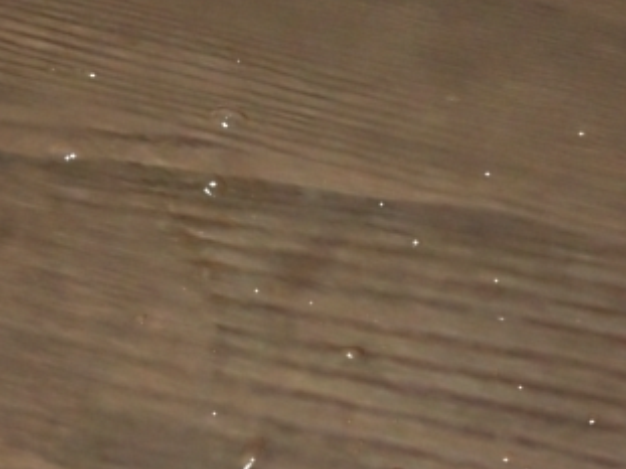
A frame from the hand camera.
1. Give me the depth of the surface at (455, 77). [m] Format: JSON
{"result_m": 0.466}
2. the surface at (443, 81) or the surface at (526, 337) nearer to camera
Format: JSON
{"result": "surface at (526, 337)"}
3. Not the pixel distance, the real one: how far is the surface at (204, 210) from the surface at (202, 119)? [m] Format: JSON
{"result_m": 0.036}
4. Along the viewing direction, how far away is the surface at (204, 210)? [m] Format: JSON
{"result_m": 0.424}
5. How much distance separates the camera from the surface at (202, 119)? [m] Format: JSON
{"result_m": 0.448}
6. In this picture, how far from the camera is the surface at (87, 153)? [m] Format: JSON
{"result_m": 0.437}
7. At what distance from the camera does the surface at (558, 363) appear? [m] Format: JSON
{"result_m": 0.394}
